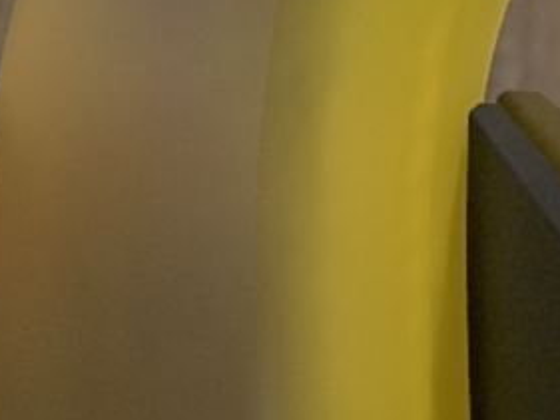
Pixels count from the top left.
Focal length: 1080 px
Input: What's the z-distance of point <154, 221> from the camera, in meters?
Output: 0.072 m.
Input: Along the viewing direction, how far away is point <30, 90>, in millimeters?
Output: 80 mm.
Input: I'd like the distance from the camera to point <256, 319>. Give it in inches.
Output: 2.7 in.
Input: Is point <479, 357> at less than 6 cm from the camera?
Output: No.
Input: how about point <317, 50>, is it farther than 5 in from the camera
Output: No.
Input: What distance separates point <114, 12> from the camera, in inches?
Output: 3.1 in.
